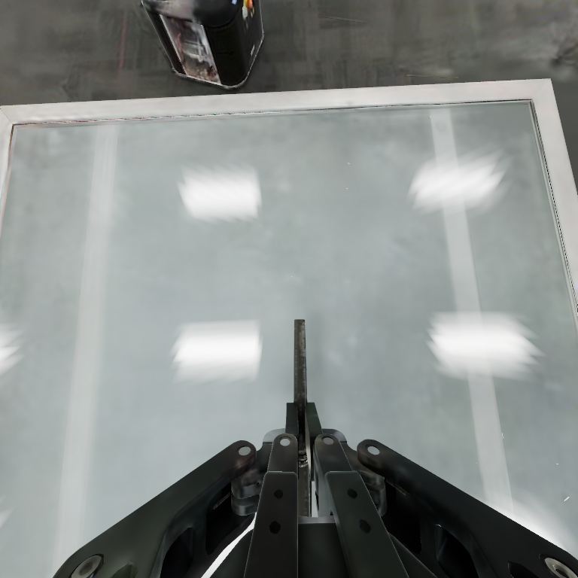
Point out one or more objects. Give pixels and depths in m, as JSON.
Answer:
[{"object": "dark pen", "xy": [300, 404], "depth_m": 0.124}]

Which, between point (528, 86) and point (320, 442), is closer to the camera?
point (320, 442)

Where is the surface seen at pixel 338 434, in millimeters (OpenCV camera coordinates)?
(26, 78, 100)

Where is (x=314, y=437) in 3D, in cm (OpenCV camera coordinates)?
(1.3, 7.6, 9.5)

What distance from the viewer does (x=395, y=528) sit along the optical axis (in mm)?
72

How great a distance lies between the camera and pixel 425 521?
6.3 cm

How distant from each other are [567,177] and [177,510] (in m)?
0.41

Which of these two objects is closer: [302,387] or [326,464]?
[326,464]

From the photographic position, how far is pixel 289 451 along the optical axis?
8.1cm

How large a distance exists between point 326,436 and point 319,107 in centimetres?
31.3

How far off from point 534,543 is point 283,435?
0.262 ft

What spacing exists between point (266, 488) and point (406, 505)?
0.06 metres

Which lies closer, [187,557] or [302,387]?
[187,557]

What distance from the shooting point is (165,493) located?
0.06m

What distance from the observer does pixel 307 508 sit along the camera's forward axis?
11.6cm

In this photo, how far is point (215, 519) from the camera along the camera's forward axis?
0.242ft

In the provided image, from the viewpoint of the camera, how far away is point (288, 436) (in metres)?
0.09

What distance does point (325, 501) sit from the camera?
6.7 centimetres
